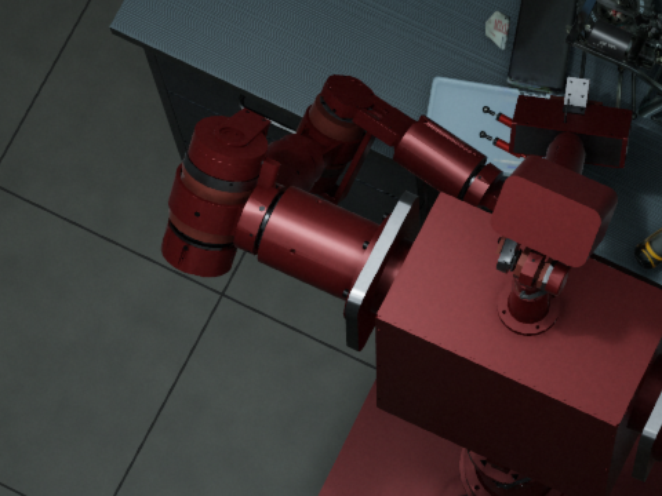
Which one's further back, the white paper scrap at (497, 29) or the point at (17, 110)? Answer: the point at (17, 110)
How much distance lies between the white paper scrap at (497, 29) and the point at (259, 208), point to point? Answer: 70 centimeters
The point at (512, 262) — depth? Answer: 350 centimeters
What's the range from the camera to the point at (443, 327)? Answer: 361 centimeters
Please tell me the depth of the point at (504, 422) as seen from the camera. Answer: 372 centimeters
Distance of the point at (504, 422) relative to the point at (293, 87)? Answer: 75 centimeters
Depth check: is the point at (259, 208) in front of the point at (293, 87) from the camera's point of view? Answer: yep
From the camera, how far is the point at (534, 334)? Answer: 360 centimeters
